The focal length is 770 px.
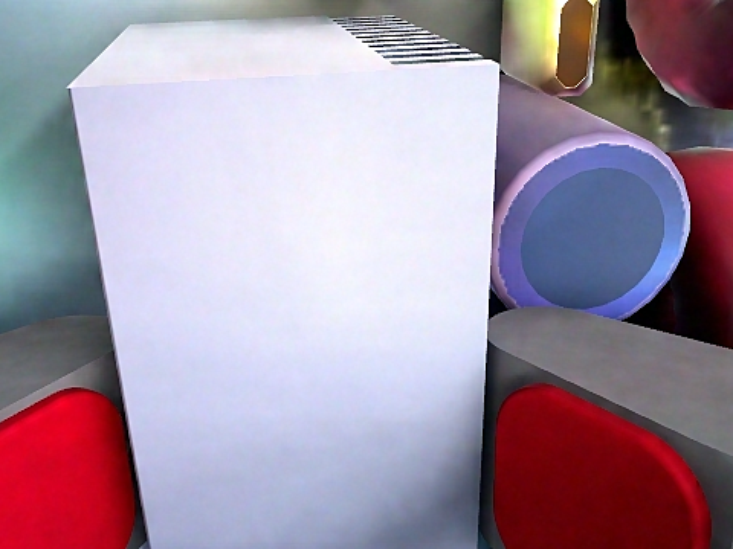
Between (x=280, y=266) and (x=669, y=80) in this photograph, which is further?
(x=669, y=80)

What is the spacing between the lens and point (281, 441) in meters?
0.107

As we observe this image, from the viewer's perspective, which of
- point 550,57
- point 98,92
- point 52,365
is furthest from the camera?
point 550,57

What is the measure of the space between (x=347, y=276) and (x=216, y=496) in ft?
0.123

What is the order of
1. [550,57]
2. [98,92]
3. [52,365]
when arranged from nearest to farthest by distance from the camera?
[98,92] → [52,365] → [550,57]

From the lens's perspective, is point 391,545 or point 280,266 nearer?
point 280,266

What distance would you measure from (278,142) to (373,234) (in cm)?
1.7

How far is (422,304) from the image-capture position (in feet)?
0.335

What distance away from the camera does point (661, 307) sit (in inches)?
6.56

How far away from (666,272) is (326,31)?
2.63 inches

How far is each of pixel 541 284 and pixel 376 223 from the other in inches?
1.39

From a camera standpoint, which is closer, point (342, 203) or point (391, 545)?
point (342, 203)

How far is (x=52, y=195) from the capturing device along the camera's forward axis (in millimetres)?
155

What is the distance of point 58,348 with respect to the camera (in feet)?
0.363

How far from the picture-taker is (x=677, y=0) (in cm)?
13.7

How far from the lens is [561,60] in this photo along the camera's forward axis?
137 mm

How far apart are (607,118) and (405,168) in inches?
3.58

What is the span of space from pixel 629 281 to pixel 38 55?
113 millimetres

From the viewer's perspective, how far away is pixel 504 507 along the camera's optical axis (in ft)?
0.361

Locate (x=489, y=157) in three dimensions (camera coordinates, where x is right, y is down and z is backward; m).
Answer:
(0.015, -0.014, -0.095)

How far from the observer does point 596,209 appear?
0.116 metres

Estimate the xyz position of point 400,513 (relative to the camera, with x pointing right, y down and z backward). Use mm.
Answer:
(5, 36, -116)

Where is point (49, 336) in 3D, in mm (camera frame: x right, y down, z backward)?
(-47, 9, -115)
